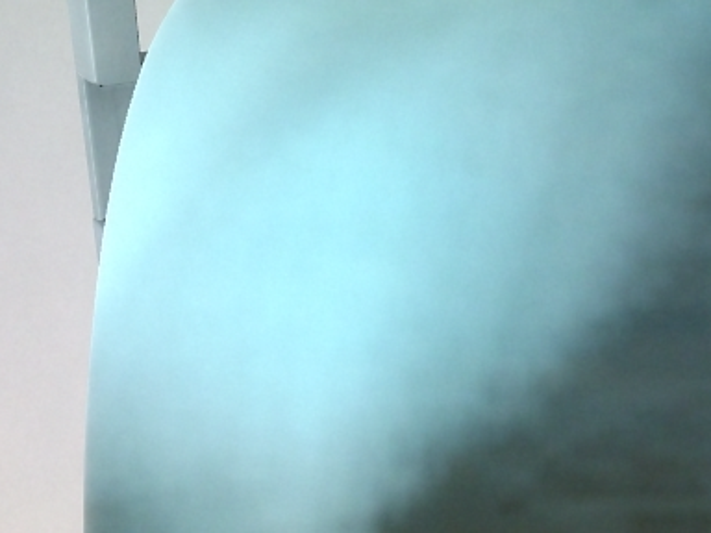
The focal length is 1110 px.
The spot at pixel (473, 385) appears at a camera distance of 6.8 cm.
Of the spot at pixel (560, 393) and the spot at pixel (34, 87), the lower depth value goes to the spot at pixel (560, 393).
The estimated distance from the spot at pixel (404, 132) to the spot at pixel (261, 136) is 1.0 cm.
